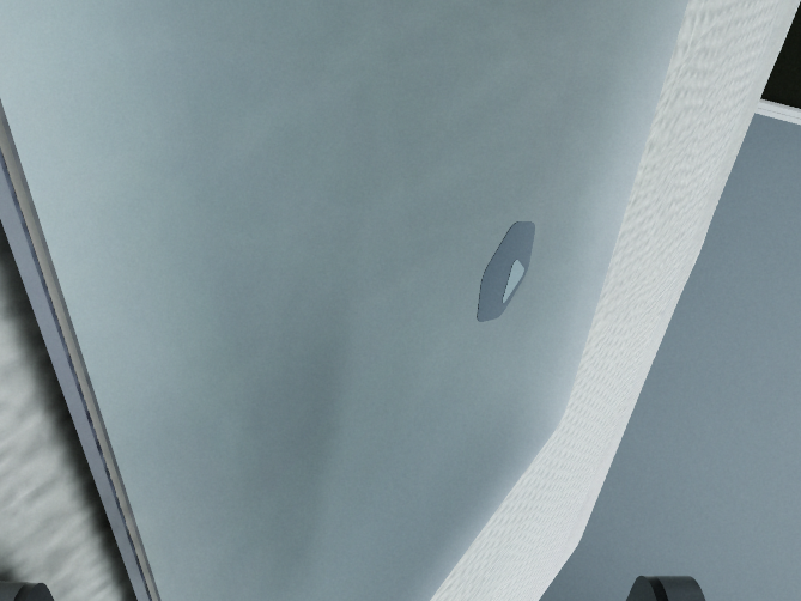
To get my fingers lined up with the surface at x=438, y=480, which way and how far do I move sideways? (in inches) Right by 1.0in.
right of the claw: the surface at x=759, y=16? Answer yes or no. Yes.
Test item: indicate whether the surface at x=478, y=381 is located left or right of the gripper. Right.
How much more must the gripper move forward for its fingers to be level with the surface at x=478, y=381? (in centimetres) ~7.8cm.
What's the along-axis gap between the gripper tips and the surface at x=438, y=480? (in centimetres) ~6.6cm.
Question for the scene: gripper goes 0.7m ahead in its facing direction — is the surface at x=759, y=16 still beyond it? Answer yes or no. No.
